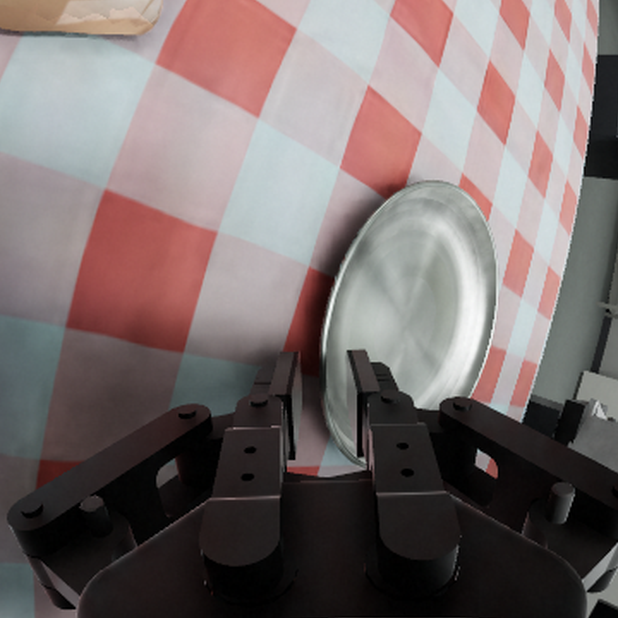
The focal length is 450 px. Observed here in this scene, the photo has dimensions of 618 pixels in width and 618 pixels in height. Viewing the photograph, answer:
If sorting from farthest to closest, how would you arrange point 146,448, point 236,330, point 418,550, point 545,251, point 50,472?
point 545,251 → point 236,330 → point 50,472 → point 146,448 → point 418,550

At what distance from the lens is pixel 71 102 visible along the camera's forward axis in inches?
4.05

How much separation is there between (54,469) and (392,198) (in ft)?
0.495

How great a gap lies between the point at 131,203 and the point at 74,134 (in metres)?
0.026

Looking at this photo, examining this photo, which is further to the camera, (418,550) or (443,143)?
(443,143)

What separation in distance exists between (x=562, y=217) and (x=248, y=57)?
31.3 centimetres

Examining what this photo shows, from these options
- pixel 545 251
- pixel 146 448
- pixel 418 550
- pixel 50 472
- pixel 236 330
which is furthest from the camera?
pixel 545 251

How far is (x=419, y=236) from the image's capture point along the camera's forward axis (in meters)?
0.206

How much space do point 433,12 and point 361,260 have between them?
136mm

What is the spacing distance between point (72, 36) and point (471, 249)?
0.680ft

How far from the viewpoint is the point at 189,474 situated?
109 millimetres

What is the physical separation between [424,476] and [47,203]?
0.112m

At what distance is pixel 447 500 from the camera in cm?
6.4

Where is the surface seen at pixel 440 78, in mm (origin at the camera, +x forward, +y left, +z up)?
(199, -64, 117)

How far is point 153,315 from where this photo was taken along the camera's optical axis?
0.435 feet

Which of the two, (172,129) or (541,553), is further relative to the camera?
(172,129)

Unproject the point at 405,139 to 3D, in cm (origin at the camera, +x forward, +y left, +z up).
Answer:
(19.1, -4.3, 7.7)

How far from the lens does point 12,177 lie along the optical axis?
9.7 cm

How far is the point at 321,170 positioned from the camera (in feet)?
0.539

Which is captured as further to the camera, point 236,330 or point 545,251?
point 545,251

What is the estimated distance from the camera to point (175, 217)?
131 mm

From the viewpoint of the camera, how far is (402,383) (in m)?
0.220

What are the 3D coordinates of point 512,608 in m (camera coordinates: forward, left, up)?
(0.050, -0.029, -0.043)
